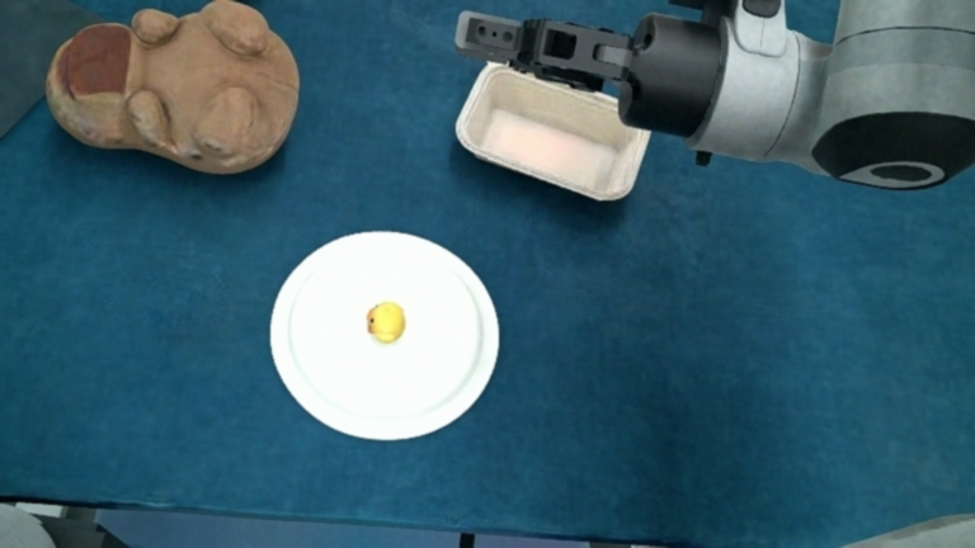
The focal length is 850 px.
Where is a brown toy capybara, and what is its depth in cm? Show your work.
Location: (187, 86)
Edges: (58, 49), (296, 104)
Span in pixels = sqrt((296 - 58)**2 + (104 - 49)**2) = 244 px
Real span ~ 20.7 cm
Depth = focal length * real span / span in pixels = 850 * 20.7 / 244 = 72.1 cm
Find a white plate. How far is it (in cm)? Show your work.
Location: (392, 376)
Edges: (270, 336), (498, 336)
Span in pixels = 498 - 270 = 228 px
Real span ~ 20.4 cm
Depth = focal length * real span / span in pixels = 850 * 20.4 / 228 = 76.1 cm
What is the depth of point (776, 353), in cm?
81.2
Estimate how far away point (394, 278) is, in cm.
77.0
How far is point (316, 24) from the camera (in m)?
0.918
